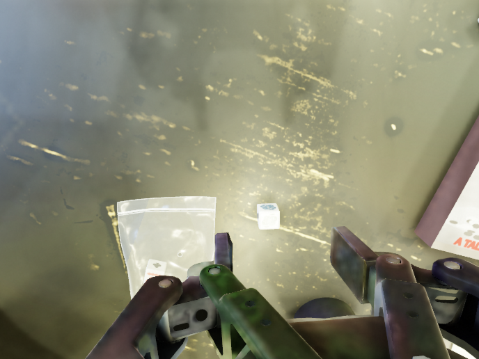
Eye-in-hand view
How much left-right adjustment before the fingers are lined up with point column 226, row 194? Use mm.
Left 25 millimeters
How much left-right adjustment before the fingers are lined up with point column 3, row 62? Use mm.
Left 177 millimeters
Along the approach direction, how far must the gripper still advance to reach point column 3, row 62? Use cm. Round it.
8 centimeters
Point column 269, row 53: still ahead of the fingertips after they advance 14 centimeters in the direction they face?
Nope
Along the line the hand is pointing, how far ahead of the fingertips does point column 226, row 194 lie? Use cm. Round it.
9 centimeters
